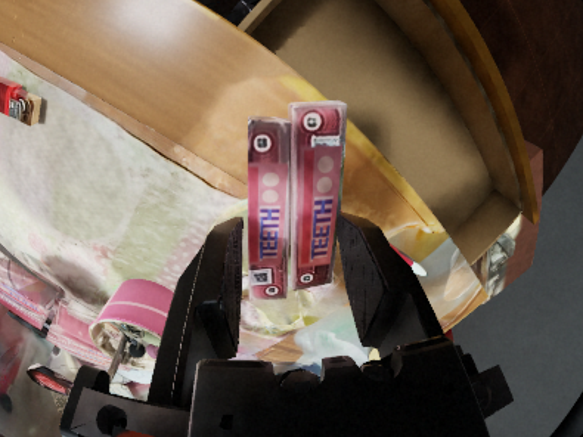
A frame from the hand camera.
point [53, 359] depth from viewpoint (centimeters) = 17.6
point [290, 402] depth from viewpoint (centimeters) = 2.4
point [341, 34] depth from viewpoint (centimeters) = 18.2
point [520, 337] depth from viewpoint (centimeters) = 107.7
point [288, 170] depth from viewpoint (centimeters) = 8.8
point [378, 74] depth from viewpoint (centimeters) = 20.5
true distance point [378, 74] to point [121, 293] (centimeters) = 27.9
